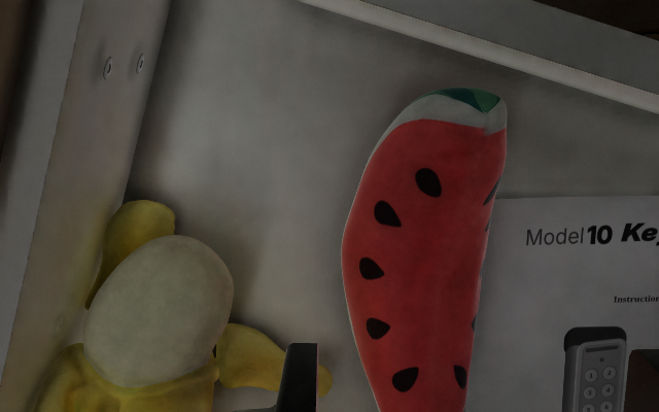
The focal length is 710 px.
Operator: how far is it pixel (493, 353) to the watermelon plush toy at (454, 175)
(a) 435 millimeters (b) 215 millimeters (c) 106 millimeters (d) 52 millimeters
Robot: c
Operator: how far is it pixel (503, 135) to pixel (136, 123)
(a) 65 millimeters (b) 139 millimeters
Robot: b
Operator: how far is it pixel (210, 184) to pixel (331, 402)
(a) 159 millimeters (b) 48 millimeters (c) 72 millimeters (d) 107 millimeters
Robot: d
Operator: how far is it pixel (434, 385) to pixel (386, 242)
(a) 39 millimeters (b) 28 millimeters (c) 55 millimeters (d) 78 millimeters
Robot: c
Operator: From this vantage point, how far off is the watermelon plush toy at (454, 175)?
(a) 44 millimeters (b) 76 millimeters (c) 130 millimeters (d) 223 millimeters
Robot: d
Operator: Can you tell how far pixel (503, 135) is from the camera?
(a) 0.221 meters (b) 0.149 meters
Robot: a
